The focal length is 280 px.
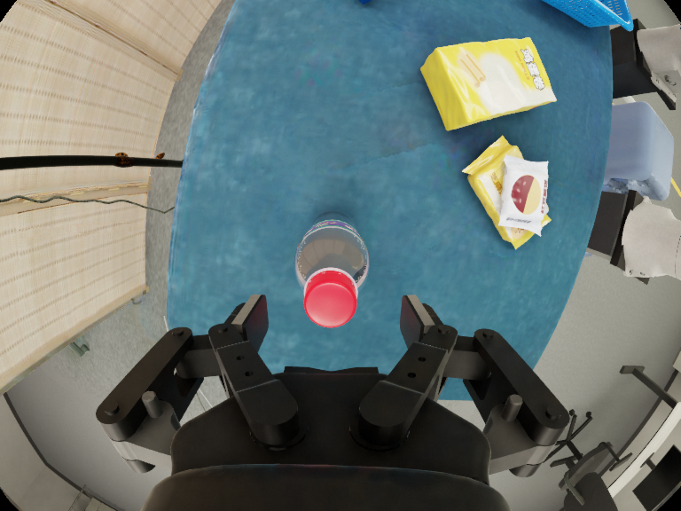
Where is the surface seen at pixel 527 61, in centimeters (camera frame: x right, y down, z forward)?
(24.6, -25.5, 25.5)

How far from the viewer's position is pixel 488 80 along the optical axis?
0.264 m

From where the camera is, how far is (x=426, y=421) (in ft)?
0.207

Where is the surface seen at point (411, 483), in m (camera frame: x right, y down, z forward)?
(0.009, 0.028, 0.026)

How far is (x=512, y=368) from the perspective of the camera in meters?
0.079

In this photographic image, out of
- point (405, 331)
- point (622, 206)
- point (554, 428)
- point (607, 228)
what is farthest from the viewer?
point (607, 228)

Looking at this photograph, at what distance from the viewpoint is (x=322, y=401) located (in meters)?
0.072

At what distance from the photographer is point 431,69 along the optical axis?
11.59 inches

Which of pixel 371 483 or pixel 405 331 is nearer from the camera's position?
pixel 371 483

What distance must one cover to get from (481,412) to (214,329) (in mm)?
111

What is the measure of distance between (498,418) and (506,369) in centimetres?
1.8

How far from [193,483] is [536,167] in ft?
1.460

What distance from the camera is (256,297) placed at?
0.467 feet

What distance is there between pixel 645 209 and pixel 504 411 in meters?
0.656

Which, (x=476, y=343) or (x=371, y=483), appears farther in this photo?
(x=476, y=343)

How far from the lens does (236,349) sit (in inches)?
3.38

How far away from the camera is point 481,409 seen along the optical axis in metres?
0.088
